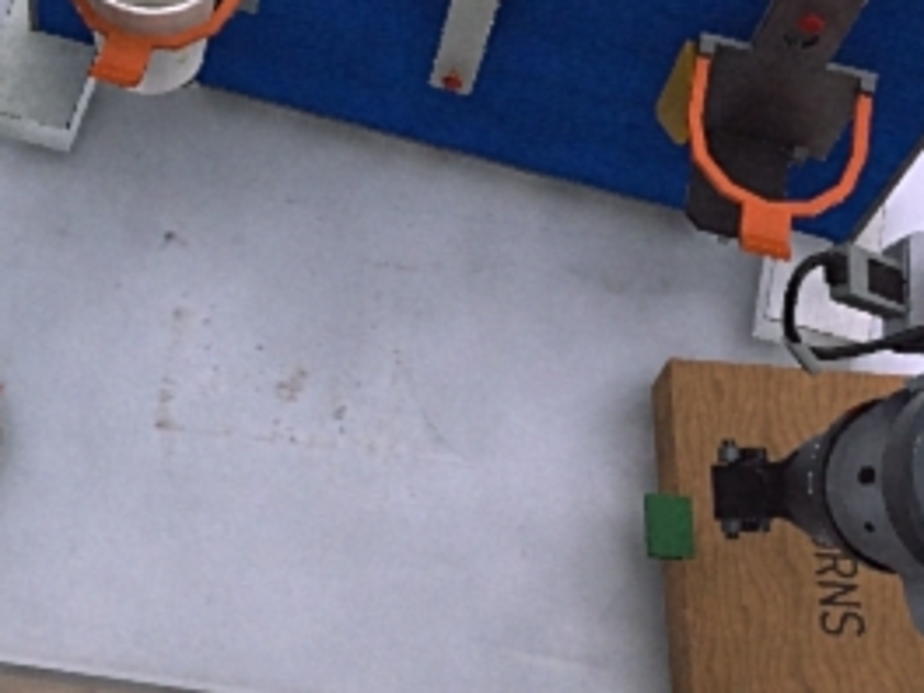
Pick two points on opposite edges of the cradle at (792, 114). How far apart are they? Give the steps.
Real size: about 9.5 cm
Endpoints: (669, 84), (867, 133)
Size in pixels = sqrt((867 - 669)^2 + (133 - 84)^2) = 204 px
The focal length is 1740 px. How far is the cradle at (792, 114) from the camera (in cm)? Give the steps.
Distance = focal length * real size / size in pixels = 1740 * 9.5 / 204 = 81.0 cm
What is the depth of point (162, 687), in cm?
88.1
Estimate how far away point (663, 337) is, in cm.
99.6
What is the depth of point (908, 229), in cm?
104.4
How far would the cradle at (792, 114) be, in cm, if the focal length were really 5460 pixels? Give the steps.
Distance = focal length * real size / size in pixels = 5460 * 9.5 / 204 = 254.3 cm
